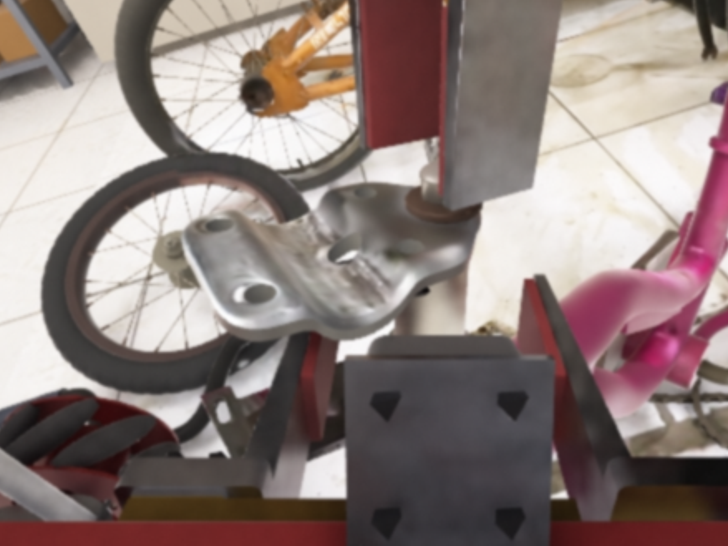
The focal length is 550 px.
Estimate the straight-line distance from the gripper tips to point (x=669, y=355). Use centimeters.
41.6 centimeters

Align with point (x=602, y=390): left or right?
right

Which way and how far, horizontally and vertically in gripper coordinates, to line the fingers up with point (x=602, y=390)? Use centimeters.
right by 11.3 centimeters, down by 14.7 centimeters

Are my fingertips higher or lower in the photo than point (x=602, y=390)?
higher

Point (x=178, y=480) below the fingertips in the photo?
yes

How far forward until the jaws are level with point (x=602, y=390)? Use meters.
0.111 meters

